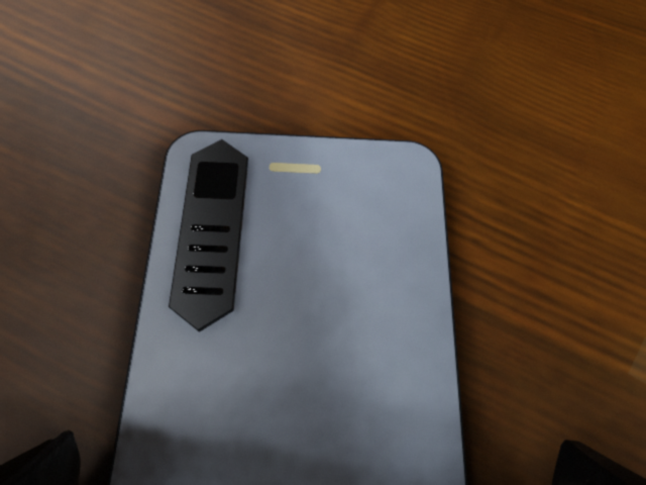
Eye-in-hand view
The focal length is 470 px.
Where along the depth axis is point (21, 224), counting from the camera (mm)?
~117 mm

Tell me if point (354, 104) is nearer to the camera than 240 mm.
yes

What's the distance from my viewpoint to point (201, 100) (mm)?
~134 mm

